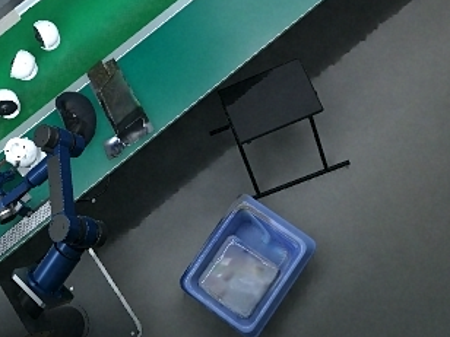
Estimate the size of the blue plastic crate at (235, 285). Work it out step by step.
Actual size ≈ 51.4 cm
Edge pixels: (214, 313), (280, 217)
Apparent size = √((280 - 214)² + (313 - 217)²) = 116 px
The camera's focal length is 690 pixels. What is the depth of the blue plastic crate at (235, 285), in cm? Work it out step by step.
Depth = focal length × actual size / apparent size = 690 × 51.4 / 116 = 305.7 cm
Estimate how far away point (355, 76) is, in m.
3.355
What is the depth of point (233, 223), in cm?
310.5
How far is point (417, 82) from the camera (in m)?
3.303
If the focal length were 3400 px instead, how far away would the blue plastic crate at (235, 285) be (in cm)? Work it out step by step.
Depth = focal length × actual size / apparent size = 3400 × 51.4 / 116 = 1506.6 cm
